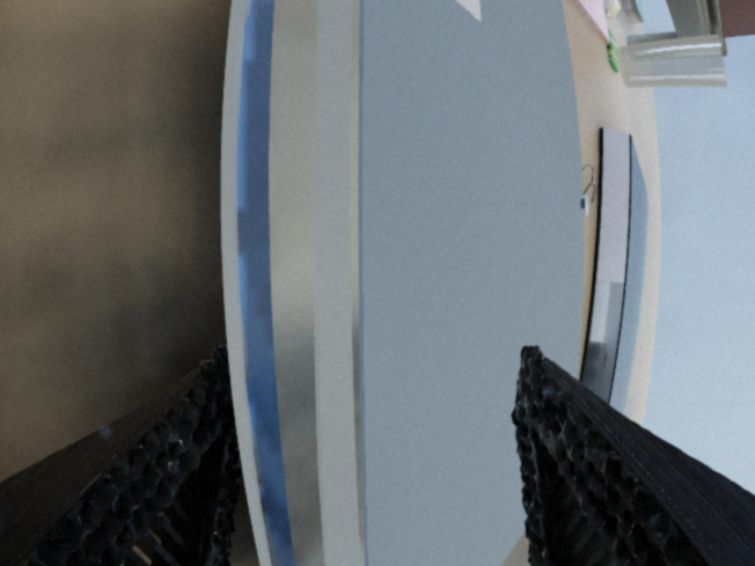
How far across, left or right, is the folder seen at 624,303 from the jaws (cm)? Right by 19.6cm
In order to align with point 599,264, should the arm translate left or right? Right
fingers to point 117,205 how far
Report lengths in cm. Approximately 7.2cm
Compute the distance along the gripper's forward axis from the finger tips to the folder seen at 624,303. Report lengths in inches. Approximately 8.0in
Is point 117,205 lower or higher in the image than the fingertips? Higher
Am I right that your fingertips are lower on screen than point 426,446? No
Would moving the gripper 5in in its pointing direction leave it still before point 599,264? Yes
